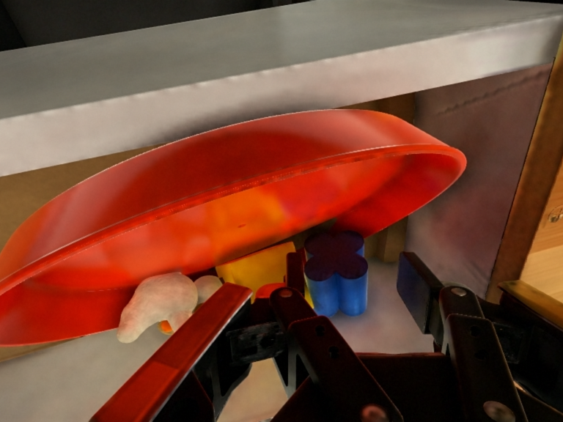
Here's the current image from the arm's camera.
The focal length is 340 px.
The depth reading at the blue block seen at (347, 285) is 188 mm.
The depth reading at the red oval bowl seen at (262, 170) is 64 mm.
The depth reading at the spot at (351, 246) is 199 mm.
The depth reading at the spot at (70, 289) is 153 mm.
